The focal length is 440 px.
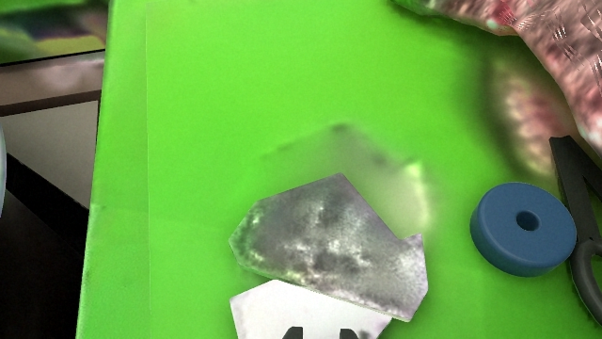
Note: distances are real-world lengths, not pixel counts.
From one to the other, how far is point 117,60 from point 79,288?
0.145 metres

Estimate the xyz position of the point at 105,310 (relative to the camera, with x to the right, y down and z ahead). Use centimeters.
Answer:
(-6.5, 4.7, 14.6)

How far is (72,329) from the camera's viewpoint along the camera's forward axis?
0.808 feet

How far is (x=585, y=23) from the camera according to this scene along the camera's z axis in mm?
153

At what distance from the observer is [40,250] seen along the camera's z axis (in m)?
0.237

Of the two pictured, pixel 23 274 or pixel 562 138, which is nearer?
pixel 562 138

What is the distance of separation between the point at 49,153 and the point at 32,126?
0.092ft

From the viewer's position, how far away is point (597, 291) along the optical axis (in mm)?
138

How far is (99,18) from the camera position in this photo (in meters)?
0.282

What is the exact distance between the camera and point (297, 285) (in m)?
0.145

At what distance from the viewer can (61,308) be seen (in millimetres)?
238

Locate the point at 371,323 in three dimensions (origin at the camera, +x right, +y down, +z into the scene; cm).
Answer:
(2.1, 4.7, 13.4)

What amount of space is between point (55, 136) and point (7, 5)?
0.081 meters

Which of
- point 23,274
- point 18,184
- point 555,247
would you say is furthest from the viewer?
point 18,184

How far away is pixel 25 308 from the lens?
0.205m

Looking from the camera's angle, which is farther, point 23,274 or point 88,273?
point 23,274

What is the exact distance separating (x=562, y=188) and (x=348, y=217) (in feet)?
0.265
